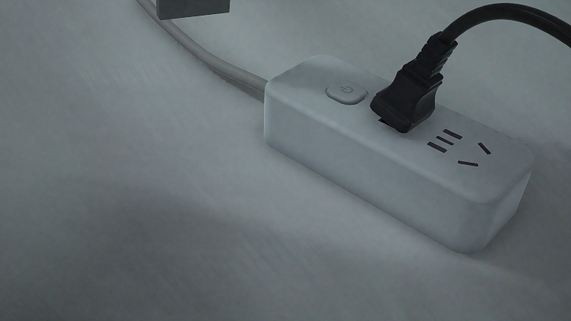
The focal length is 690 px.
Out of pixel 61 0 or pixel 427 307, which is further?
pixel 61 0

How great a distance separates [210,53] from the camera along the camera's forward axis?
373 millimetres

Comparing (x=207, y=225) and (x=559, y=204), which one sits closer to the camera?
(x=207, y=225)

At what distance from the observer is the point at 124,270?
0.258m

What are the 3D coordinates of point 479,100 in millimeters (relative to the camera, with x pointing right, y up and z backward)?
(104, 32, -366)

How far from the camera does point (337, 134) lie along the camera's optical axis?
288 mm

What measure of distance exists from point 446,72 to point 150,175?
182mm

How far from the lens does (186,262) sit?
0.861 feet

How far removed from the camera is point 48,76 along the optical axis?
1.180 ft

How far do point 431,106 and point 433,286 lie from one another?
0.077m

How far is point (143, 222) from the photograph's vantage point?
0.278 metres

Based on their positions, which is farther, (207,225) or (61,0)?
(61,0)

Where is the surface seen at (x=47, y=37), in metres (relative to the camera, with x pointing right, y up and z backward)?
(-0.136, 0.070, -0.392)

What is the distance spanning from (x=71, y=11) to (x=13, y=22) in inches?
1.38

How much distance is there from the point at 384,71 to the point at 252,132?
96 mm

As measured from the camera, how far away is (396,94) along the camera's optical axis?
0.915 feet

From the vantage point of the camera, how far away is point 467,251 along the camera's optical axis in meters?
0.273
